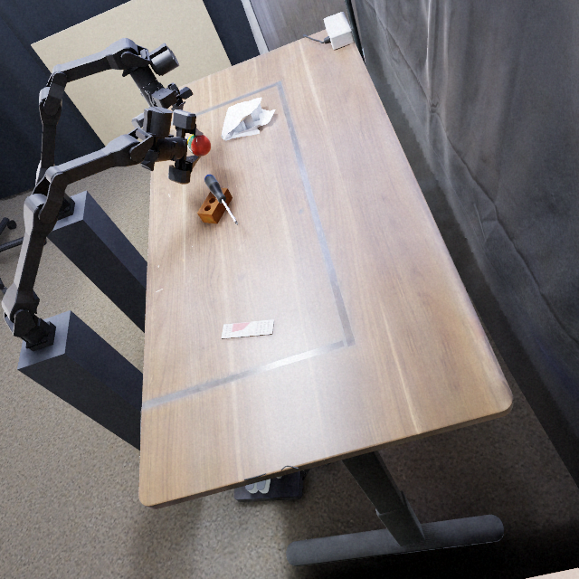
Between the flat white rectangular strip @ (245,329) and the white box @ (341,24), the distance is 1.14 meters.
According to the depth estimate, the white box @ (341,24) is 1.78 meters from the camera.
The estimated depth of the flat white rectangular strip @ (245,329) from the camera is 1.23 meters.
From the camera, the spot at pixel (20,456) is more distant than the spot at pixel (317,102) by 0.70 meters.
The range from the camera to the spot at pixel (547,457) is 1.69 meters.
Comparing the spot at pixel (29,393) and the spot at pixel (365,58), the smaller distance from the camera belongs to the spot at pixel (365,58).
